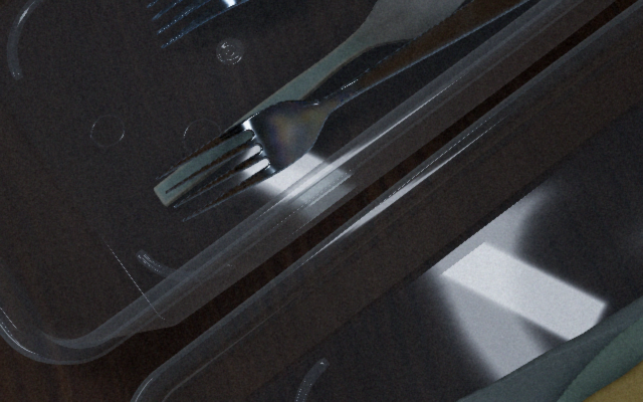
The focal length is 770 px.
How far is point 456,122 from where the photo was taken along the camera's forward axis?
11.79 inches

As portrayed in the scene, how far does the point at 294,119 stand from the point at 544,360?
0.126 meters

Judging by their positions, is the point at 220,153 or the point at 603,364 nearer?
the point at 603,364

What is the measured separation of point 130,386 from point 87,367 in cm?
1.8

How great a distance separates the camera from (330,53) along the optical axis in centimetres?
29.9

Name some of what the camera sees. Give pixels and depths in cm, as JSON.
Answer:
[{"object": "silver fork", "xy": [285, 142], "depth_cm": 29.8}]

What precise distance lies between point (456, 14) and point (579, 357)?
133 millimetres

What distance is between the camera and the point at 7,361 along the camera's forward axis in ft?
0.983

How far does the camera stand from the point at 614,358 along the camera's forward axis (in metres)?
0.262

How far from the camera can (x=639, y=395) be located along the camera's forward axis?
25.0 cm

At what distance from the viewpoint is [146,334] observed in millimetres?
296

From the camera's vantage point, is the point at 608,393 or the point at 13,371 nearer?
the point at 608,393

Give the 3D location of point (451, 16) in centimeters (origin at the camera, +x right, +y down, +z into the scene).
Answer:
(4.9, -7.0, 29.4)

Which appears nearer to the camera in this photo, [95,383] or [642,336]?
[642,336]

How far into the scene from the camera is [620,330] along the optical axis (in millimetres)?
266

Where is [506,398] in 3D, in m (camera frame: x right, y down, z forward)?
(0.064, 0.068, 0.268)

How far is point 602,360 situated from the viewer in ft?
0.861
